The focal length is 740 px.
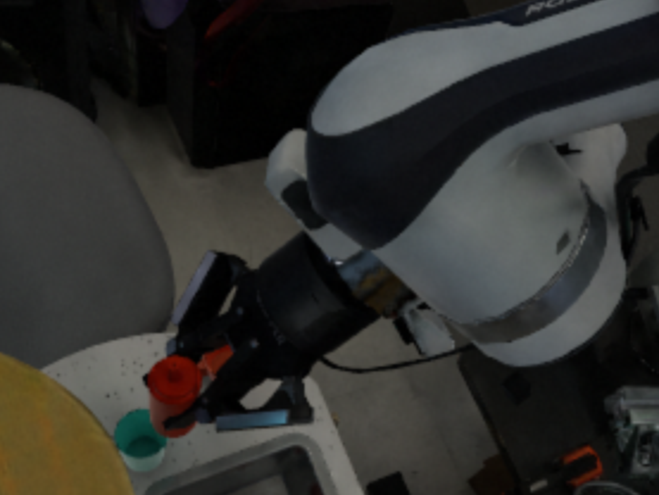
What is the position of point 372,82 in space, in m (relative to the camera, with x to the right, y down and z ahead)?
(0.018, -0.065, 0.300)

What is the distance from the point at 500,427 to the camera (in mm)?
702

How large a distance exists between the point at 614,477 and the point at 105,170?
0.76m

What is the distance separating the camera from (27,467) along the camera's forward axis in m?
0.35

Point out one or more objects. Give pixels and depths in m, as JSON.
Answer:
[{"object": "sauce bottle", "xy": [172, 379], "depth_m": 0.494}]

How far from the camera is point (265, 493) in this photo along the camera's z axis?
835 mm

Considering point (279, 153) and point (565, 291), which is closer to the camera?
point (565, 291)

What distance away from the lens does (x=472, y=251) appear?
307mm

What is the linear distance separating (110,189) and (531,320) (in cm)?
81.9

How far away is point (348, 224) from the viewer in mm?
312

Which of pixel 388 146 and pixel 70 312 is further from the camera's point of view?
pixel 70 312

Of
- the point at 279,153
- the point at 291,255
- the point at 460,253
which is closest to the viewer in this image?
the point at 460,253

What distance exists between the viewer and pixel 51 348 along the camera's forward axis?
90.3cm

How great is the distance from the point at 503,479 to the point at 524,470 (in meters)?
0.62

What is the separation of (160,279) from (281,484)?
0.31 m

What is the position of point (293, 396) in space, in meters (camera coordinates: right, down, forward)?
(-0.022, 0.095, 0.477)

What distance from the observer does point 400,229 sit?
0.30m

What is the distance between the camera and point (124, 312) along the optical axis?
3.110 ft
